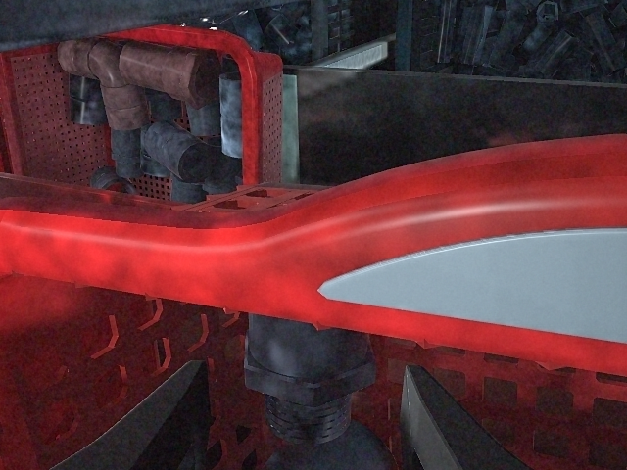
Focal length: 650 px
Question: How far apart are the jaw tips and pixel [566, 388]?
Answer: About 0.063m.

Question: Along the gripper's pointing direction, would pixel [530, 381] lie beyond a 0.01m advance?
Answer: yes

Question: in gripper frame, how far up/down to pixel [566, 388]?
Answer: It's 0.017m down.

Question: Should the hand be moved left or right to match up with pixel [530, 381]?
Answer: Going by the photo, right.

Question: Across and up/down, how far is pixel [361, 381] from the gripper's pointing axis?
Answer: Move the gripper 0.012m to the right and 0.016m down.

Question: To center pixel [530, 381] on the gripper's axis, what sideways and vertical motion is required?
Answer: Shift 0.050m to the right and 0.018m down.

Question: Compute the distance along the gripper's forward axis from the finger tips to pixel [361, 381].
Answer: I'd say 0.021m.

